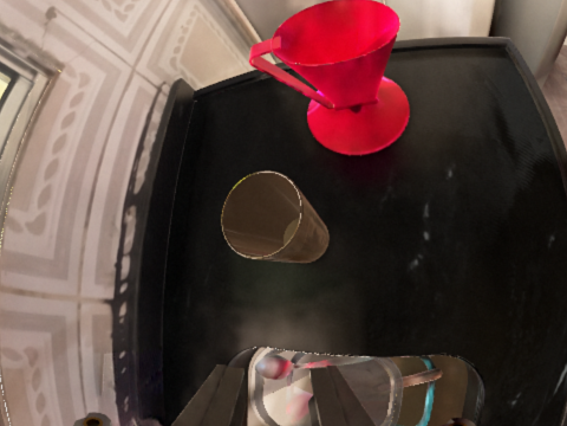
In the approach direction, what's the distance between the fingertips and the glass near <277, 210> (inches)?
5.8 in
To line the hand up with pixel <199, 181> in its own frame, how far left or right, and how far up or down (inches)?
4.7 in to the left, 5.8 in up
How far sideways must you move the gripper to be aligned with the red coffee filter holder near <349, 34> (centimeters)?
7.2 cm to the right
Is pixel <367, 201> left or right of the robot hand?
Right
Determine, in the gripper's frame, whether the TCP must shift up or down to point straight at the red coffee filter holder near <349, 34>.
Up
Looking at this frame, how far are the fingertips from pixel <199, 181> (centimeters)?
31.9 cm
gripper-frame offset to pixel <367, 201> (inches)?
3.7 in to the right, 4.2 in up, 6.3 in forward
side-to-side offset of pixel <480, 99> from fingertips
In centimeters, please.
24.6 cm to the right
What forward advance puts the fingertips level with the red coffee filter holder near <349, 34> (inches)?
3.9 in
